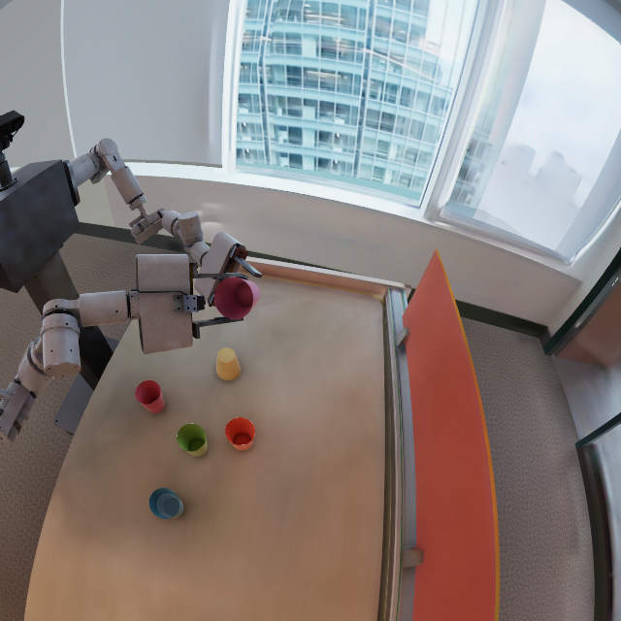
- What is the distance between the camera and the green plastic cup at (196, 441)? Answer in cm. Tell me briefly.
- Depth: 72.9 centimeters.
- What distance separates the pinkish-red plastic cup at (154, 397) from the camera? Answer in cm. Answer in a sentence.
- I'd say 79.3 centimeters.
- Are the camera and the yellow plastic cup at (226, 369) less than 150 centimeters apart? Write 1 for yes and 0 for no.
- 1
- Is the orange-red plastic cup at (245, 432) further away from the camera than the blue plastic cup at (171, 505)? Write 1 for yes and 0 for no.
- 1
